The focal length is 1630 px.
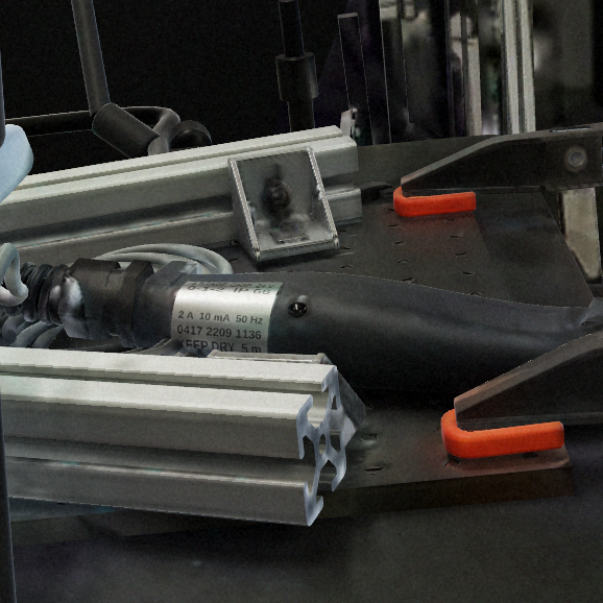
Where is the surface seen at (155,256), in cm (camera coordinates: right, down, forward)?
(-6.0, -1.9, 67.4)

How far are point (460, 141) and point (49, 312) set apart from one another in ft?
1.307

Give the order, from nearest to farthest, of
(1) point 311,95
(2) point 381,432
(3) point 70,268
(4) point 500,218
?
1. (2) point 381,432
2. (3) point 70,268
3. (4) point 500,218
4. (1) point 311,95

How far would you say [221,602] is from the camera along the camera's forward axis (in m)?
0.483

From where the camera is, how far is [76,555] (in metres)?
0.518

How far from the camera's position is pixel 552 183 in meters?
0.772

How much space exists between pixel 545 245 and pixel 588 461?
0.226 meters

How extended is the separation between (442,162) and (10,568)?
464mm

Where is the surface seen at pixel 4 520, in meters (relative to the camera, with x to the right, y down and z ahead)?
(-0.063, 0.047, 0.346)

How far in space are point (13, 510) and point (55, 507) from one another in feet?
0.047

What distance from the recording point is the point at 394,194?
0.785m

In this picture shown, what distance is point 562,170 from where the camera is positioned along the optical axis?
30.30 inches

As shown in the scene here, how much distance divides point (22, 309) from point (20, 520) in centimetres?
10.7

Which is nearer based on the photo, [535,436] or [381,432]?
[535,436]

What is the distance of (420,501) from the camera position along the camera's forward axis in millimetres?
525

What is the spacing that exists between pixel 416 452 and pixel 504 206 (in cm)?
30.1

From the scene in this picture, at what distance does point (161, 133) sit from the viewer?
0.979 metres

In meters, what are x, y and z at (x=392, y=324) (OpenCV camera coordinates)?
(0.032, 0.008, 0.566)

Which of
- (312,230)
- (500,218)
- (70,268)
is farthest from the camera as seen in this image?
(500,218)

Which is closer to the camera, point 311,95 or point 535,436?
point 535,436

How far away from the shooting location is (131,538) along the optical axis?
52.5cm

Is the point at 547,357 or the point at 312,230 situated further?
the point at 312,230

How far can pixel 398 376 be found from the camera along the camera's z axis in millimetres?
568
